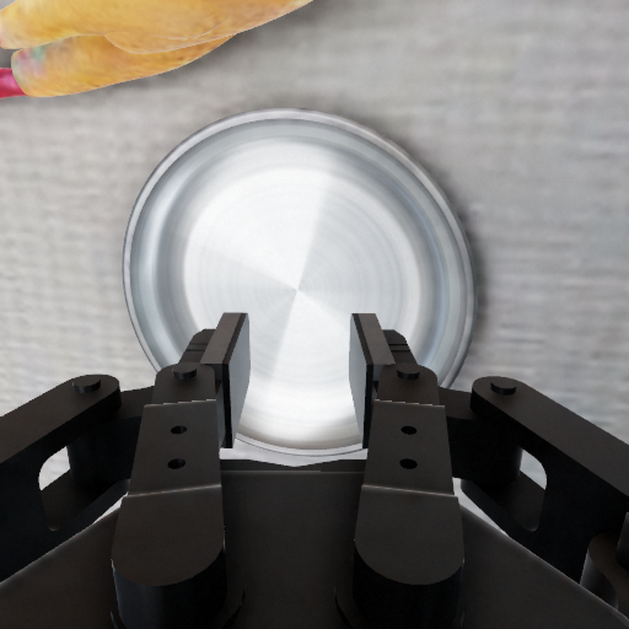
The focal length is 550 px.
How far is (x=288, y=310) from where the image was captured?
0.752ft

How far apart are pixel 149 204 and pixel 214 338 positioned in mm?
97

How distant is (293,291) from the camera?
0.23 meters

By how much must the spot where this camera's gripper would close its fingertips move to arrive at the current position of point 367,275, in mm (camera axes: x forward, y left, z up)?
(60, -25, 26)

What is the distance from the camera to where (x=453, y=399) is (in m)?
0.12

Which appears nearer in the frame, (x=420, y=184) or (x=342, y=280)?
(x=420, y=184)

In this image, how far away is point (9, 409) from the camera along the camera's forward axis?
286mm

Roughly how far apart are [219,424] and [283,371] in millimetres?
118

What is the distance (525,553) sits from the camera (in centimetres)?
7.2

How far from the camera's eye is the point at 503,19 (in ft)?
0.58

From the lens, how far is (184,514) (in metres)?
0.07

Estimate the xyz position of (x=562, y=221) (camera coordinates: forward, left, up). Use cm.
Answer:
(19.5, -8.7, 3.3)

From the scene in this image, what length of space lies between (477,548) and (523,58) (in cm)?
16.4

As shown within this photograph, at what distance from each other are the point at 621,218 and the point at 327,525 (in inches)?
6.56

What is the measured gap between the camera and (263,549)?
0.07m

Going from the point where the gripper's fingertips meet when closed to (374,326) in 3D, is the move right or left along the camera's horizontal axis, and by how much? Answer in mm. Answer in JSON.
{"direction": "right", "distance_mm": 20}

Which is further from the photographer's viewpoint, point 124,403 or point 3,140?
point 3,140

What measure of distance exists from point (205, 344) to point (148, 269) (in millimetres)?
96

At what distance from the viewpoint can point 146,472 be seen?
76 millimetres

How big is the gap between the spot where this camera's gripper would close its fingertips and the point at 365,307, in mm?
71

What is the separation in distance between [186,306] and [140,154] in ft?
0.21

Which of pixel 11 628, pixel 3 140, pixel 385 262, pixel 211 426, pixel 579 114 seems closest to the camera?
pixel 11 628

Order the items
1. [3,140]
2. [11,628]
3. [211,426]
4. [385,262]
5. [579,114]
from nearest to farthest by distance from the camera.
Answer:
[11,628], [211,426], [579,114], [385,262], [3,140]

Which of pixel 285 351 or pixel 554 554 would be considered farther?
pixel 285 351

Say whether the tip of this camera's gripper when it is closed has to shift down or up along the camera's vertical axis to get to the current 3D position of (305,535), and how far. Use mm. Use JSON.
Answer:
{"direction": "down", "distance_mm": 19}

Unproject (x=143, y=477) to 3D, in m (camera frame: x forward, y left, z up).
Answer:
(0.075, 0.023, -0.022)

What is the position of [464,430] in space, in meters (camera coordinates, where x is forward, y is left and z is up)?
(0.111, -0.030, -0.023)
